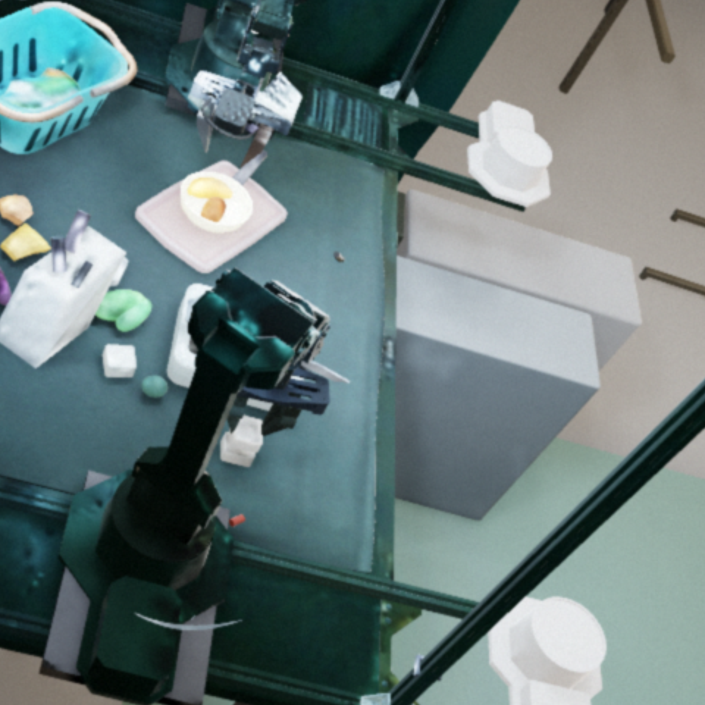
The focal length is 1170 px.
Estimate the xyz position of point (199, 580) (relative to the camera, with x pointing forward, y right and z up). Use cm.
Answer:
(136.1, -18.1, -27.0)

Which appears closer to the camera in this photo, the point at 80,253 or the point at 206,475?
the point at 206,475

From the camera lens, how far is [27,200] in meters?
1.668

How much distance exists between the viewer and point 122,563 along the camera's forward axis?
129.1 cm

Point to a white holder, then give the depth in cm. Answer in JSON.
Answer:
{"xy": [68, 298], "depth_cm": 150.7}

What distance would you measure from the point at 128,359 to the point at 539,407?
3.451ft

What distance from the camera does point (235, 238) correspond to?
5.899 ft

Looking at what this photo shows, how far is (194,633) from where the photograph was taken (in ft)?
4.325

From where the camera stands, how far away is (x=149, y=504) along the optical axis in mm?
1288

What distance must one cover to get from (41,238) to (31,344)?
0.638ft

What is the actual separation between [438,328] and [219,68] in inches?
25.53

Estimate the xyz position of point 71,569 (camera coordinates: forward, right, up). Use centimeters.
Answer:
(130.4, -32.2, -24.7)

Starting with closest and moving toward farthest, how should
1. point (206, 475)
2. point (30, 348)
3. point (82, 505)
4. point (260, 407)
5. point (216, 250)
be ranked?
1. point (206, 475)
2. point (82, 505)
3. point (30, 348)
4. point (260, 407)
5. point (216, 250)

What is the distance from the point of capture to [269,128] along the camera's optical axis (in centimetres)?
170.9

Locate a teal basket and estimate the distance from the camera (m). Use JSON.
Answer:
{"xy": [85, 55], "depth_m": 1.839}

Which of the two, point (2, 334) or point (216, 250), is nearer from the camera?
point (2, 334)

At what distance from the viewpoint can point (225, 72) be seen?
1914mm

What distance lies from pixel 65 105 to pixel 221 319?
2.595ft

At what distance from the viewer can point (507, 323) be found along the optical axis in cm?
233.1
